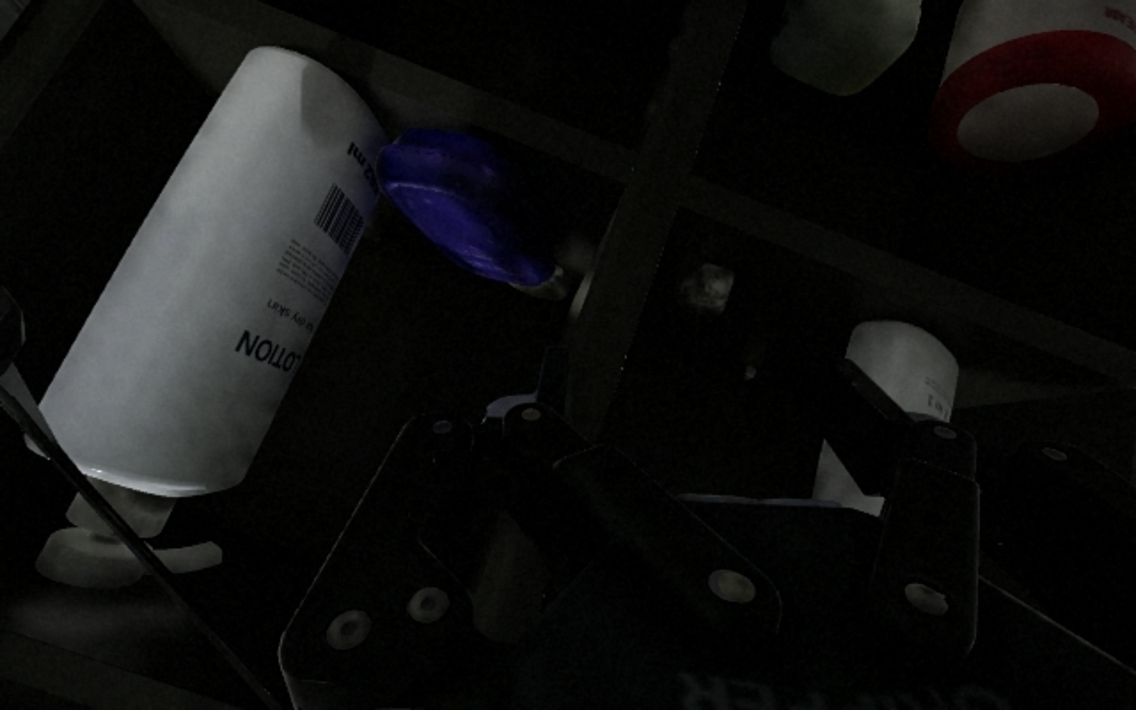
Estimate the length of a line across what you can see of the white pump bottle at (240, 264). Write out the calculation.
True size ≈ 17.8 cm
Opposite edges: (116, 484), (344, 81)
Size in pixels = √((344 - 116)² + (484 - 81)²) = 463 px
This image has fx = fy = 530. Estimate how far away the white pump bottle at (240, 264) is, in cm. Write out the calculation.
Depth = focal length · true size / size in pixels = 530 · 17.8 / 463 = 20.4 cm
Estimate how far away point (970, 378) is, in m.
0.297
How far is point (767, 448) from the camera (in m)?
0.422
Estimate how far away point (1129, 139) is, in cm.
29.7
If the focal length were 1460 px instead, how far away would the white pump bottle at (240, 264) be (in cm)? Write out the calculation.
Depth = focal length · true size / size in pixels = 1460 · 17.8 / 463 = 56.1 cm
